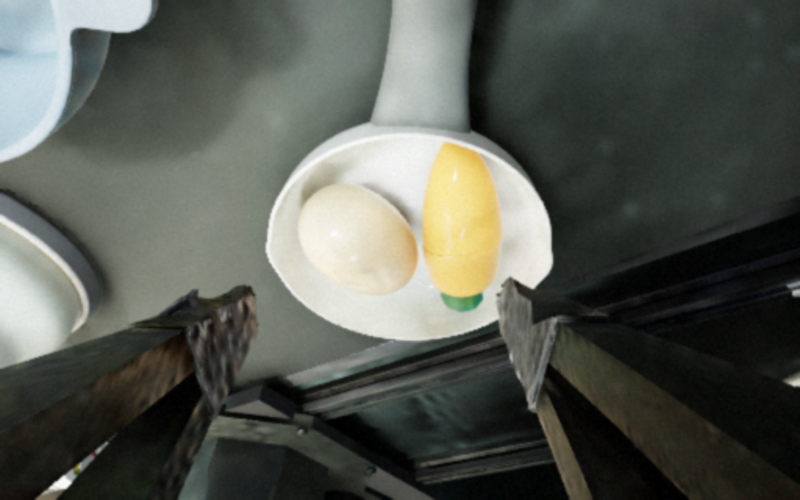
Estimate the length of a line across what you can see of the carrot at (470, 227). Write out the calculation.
Physical span ≈ 3.3 cm
Opposite edges: (421, 227), (502, 227)
Span in the image = 502 − 421 = 81 px
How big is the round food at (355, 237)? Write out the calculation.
Physical span ≈ 5.4 cm
Opposite edges: (304, 204), (412, 275)
Span in the image = √((412 − 304)² + (275 − 204)²) = 129 px
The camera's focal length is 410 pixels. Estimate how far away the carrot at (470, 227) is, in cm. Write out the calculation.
Depth = focal length × physical span ÷ span in the image = 410 × 3.3 ÷ 81 = 16.7 cm
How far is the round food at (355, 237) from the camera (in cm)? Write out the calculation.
Depth = focal length × physical span ÷ span in the image = 410 × 5.4 ÷ 129 = 17.2 cm
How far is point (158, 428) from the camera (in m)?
0.078
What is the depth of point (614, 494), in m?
0.067
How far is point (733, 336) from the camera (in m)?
0.262
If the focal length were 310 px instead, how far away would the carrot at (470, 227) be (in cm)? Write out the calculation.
Depth = focal length × physical span ÷ span in the image = 310 × 3.3 ÷ 81 = 12.6 cm
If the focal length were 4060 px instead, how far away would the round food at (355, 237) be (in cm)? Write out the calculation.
Depth = focal length × physical span ÷ span in the image = 4060 × 5.4 ÷ 129 = 170.0 cm
